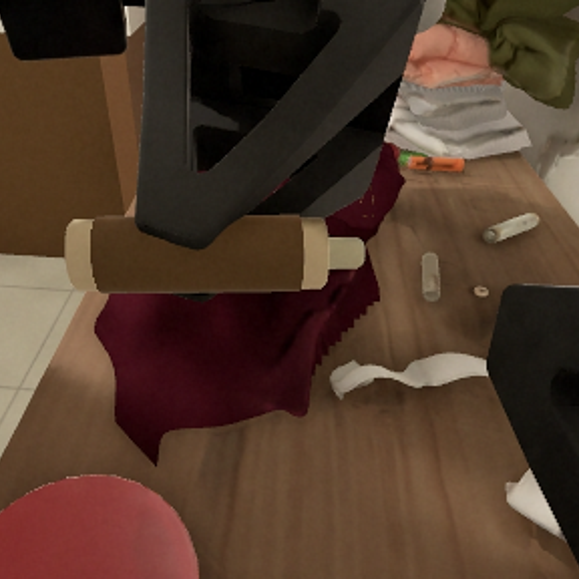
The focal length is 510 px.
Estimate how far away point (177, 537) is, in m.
0.234
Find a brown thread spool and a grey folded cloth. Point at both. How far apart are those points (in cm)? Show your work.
Brown thread spool: at (240, 262), depth ≈ 9.8 cm
Grey folded cloth: at (439, 111), depth ≈ 58.5 cm
Gap across the image ≈ 31.3 cm
Depth gap = 58.5 - 9.8 = 48.7 cm
Distance = √(gap across the image² + depth gap²) = √(31.3² + 48.7²) = 57.9 cm
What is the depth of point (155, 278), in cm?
10.0
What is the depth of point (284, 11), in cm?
12.3
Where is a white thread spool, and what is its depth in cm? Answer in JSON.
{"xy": [507, 228], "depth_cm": 46.6}
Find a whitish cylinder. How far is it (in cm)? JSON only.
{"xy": [429, 276], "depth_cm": 41.2}
